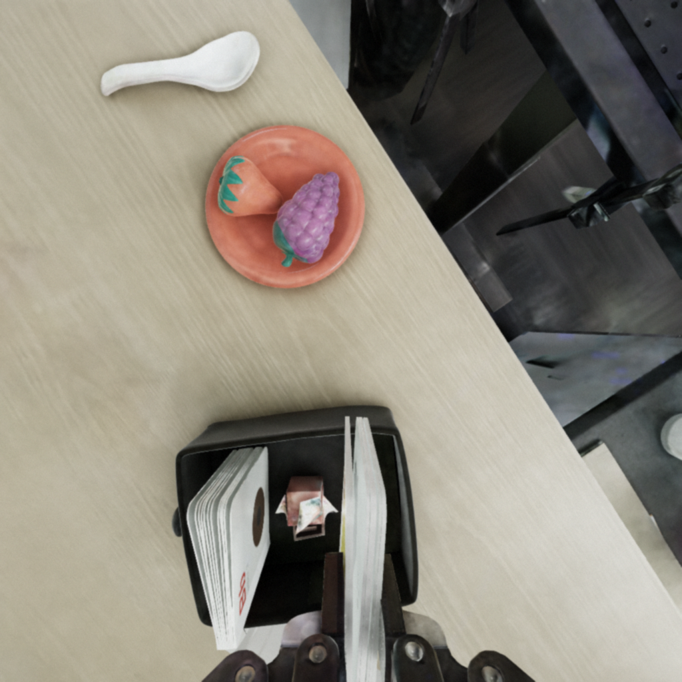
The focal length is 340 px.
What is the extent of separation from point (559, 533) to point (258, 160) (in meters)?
0.430

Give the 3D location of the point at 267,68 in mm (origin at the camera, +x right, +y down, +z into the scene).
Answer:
(-63, -232, 291)

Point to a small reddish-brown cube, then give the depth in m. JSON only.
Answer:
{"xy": [300, 499], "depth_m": 0.276}

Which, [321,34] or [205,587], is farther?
[321,34]

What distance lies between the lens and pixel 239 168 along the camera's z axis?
252mm

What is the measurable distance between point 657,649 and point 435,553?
0.757 feet

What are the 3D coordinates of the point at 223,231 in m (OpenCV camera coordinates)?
(-0.099, -0.093, 0.289)

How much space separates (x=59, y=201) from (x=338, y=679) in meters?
0.385

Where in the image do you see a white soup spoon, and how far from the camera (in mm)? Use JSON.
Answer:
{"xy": [217, 68], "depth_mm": 287}

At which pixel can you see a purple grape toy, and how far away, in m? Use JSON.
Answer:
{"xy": [308, 206], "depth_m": 0.257}

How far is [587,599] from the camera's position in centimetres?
31.9

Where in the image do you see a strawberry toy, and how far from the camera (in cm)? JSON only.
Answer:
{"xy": [235, 184], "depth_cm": 25.2}

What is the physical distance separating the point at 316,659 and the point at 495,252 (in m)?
1.098

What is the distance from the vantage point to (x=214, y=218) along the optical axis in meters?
0.288

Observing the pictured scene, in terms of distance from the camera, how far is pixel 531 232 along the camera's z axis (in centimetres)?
101.5

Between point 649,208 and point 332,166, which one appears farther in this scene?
point 649,208

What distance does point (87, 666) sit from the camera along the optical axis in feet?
1.065

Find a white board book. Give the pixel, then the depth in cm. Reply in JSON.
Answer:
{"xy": [238, 491], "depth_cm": 21.7}

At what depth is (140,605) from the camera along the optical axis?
1.052ft

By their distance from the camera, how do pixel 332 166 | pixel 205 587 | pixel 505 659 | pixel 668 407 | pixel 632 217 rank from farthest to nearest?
pixel 632 217 > pixel 668 407 > pixel 332 166 > pixel 205 587 > pixel 505 659

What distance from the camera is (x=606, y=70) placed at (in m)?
0.295

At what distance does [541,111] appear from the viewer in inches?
17.72
